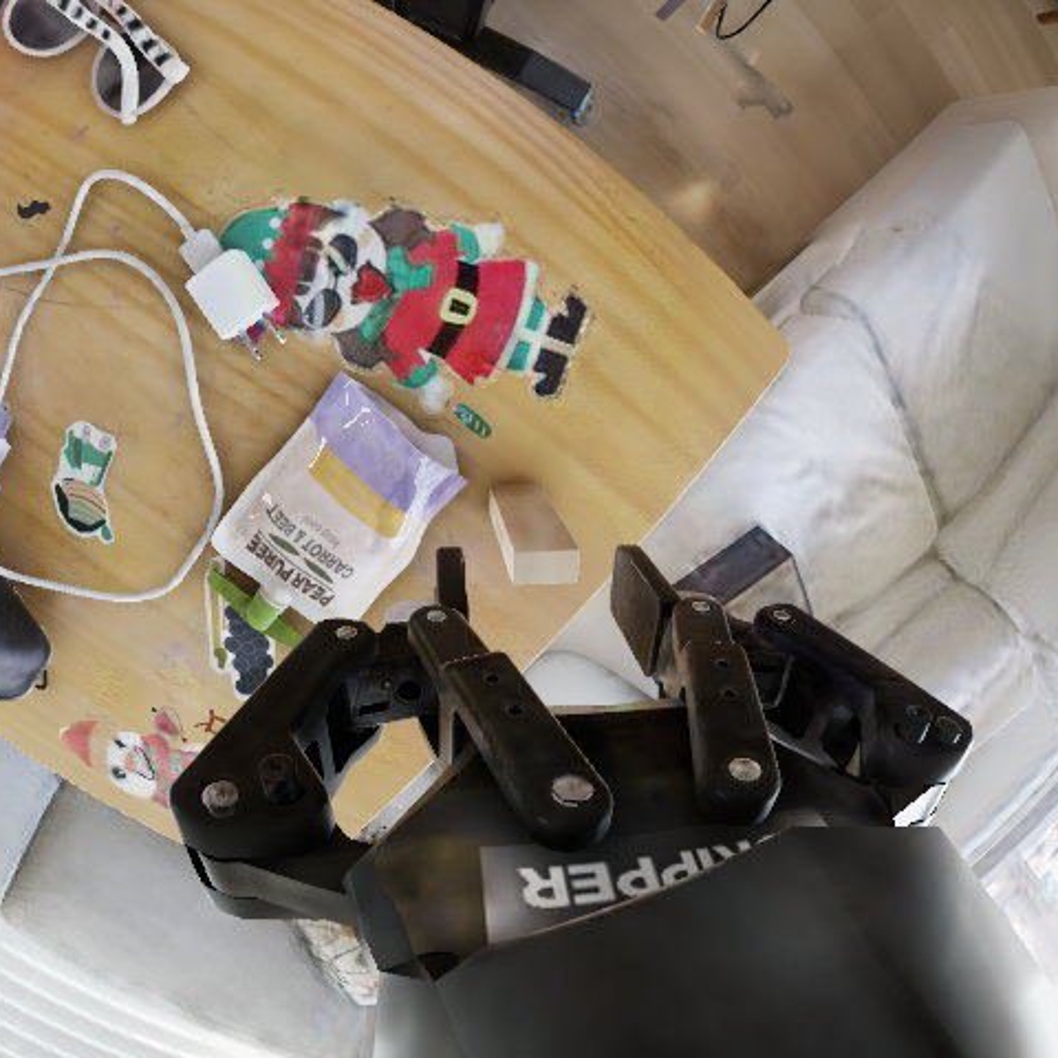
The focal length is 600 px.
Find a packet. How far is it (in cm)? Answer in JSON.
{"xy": [329, 477], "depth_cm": 25.7}
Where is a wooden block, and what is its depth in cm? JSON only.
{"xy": [521, 541], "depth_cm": 22.4}
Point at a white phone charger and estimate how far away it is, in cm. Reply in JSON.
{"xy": [245, 294], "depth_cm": 21.9}
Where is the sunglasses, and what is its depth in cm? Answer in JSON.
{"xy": [137, 82], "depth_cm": 19.2}
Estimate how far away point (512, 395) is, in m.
0.27
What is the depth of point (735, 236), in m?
1.08
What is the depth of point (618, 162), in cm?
101.5
